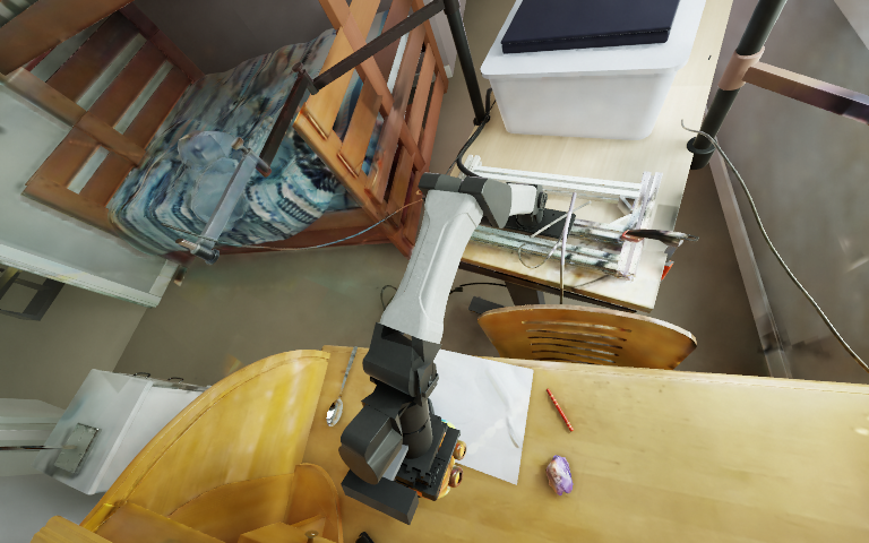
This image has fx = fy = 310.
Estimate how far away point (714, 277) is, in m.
1.31
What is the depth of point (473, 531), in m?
0.59
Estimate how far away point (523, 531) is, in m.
0.57
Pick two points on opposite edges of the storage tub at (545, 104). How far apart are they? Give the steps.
Real size ≈ 42.8 cm
Opposite edges: (481, 70), (677, 70)
Apparent size = 677 - 481 = 196 px
